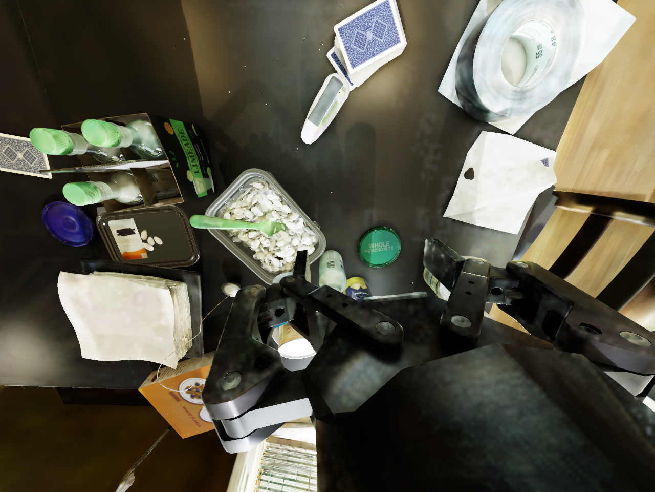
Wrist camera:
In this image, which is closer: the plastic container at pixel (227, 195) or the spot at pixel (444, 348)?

The spot at pixel (444, 348).

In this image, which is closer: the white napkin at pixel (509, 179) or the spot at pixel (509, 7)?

The spot at pixel (509, 7).

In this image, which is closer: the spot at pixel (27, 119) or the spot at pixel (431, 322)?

The spot at pixel (431, 322).

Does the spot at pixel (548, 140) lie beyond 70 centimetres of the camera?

No.

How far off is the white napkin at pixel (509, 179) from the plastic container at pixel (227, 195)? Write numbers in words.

Fifty-one centimetres.

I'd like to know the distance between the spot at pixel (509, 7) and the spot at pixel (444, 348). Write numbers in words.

Forty-six centimetres.

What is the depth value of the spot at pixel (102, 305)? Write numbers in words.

Thirty-nine centimetres.

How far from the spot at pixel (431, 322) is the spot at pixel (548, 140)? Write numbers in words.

Fifty-two centimetres.

